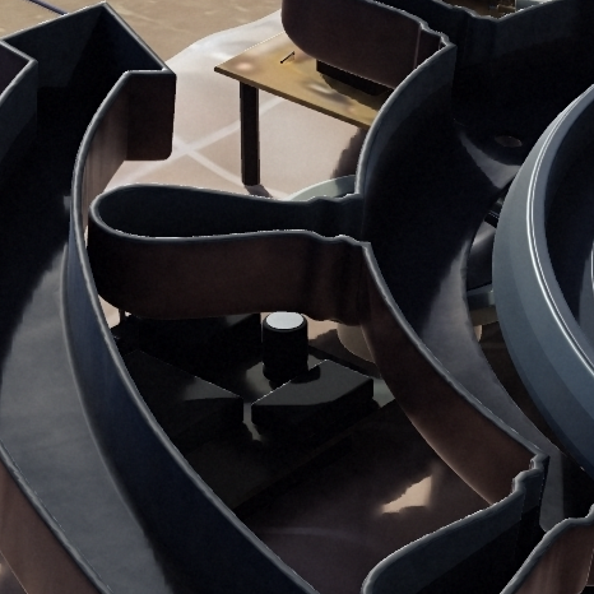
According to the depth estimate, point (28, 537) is 367 mm from the camera.
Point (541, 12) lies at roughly 504 mm from the camera.
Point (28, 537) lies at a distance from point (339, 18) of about 175 mm.
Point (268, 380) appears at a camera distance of 454 mm.
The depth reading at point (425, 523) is 430 mm.
